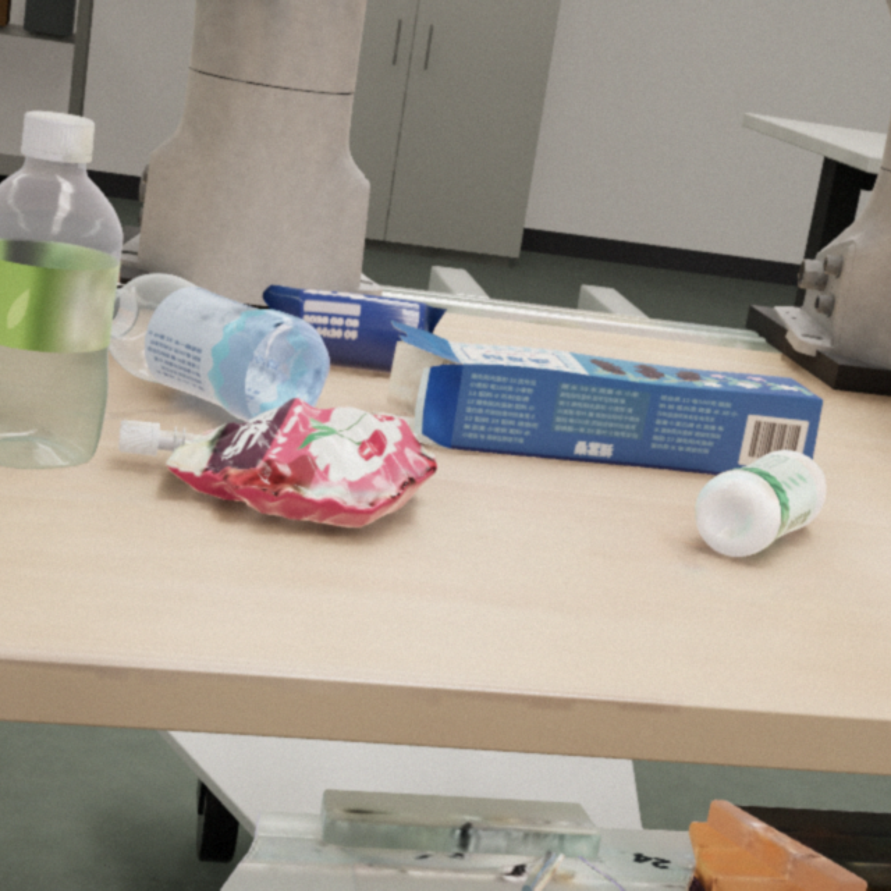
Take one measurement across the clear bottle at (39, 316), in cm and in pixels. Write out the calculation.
Real span ≈ 13.7 cm
Edges: (26, 469), (54, 161)
Span in the image = √((54 − 26)² + (469 − 161)²) = 309 px
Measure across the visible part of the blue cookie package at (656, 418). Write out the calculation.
Real span ≈ 24.1 cm
Edges: (389, 380), (815, 441)
Span in the image = √((815 − 389)² + (441 − 380)²) = 430 px
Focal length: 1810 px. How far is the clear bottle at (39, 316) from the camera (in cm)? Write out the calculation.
Depth = focal length × real span / span in the image = 1810 × 13.7 / 309 = 80.2 cm
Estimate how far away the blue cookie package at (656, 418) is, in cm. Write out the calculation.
Depth = focal length × real span / span in the image = 1810 × 24.1 / 430 = 101.4 cm
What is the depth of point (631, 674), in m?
0.70
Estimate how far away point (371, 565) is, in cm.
76.8
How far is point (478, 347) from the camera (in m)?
1.00
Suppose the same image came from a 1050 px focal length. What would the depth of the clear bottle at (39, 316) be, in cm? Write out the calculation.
Depth = focal length × real span / span in the image = 1050 × 13.7 / 309 = 46.6 cm
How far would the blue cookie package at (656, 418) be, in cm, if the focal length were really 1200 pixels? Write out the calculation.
Depth = focal length × real span / span in the image = 1200 × 24.1 / 430 = 67.3 cm
